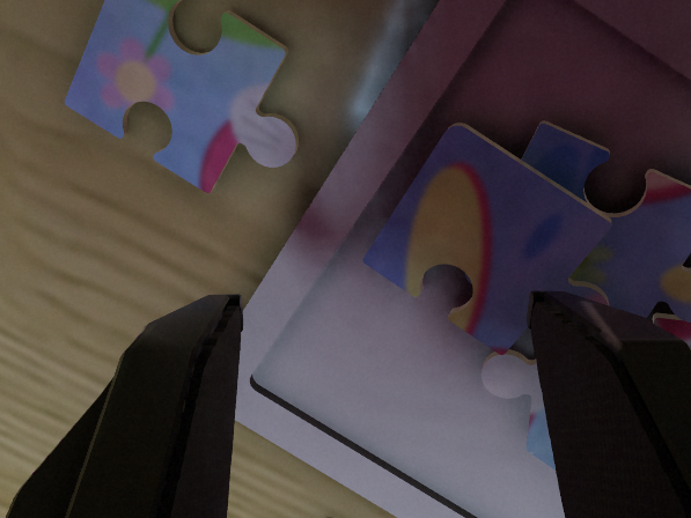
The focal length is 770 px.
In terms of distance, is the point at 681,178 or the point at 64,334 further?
the point at 64,334

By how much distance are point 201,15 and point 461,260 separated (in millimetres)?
60

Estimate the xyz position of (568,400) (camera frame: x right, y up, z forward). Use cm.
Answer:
(2.6, -1.7, 9.0)

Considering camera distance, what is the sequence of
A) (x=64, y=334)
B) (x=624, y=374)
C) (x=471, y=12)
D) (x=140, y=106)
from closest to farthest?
1. (x=624, y=374)
2. (x=471, y=12)
3. (x=140, y=106)
4. (x=64, y=334)

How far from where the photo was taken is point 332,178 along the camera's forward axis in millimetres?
131

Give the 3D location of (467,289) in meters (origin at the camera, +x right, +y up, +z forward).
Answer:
(0.022, -0.006, 0.138)

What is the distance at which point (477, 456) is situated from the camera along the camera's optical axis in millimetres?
153

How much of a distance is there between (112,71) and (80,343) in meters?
0.061

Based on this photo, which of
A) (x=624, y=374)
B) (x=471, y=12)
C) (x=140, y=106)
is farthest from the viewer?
(x=140, y=106)

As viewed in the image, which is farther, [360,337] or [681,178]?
[360,337]

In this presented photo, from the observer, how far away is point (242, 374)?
0.152 meters

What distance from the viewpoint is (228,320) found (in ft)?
0.307

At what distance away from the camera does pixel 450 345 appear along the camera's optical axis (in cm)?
14.3

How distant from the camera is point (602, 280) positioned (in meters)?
0.127

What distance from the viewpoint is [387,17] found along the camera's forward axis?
4.87 inches

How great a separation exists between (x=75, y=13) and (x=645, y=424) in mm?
113

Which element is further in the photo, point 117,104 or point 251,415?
point 251,415

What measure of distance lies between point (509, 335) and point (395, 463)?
4.2 centimetres

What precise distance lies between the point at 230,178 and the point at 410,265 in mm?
36

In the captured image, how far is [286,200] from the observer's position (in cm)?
14.0

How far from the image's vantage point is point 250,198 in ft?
0.463

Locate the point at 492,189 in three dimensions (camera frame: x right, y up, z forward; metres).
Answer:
(0.024, 0.011, 0.125)
